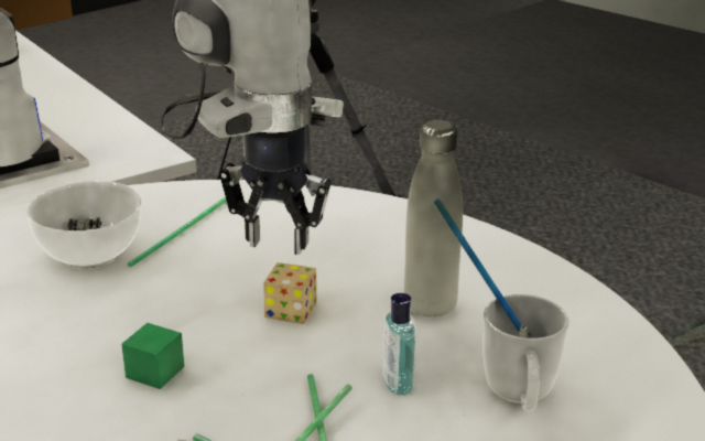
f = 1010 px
Measured from the camera, the white bowl at (50, 215) is 143.2 centimeters away.
The camera is separated from the green cube at (145, 347) by 114.4 centimeters.
In reality, the green cube at (145, 347) is 8.0 centimeters wide.
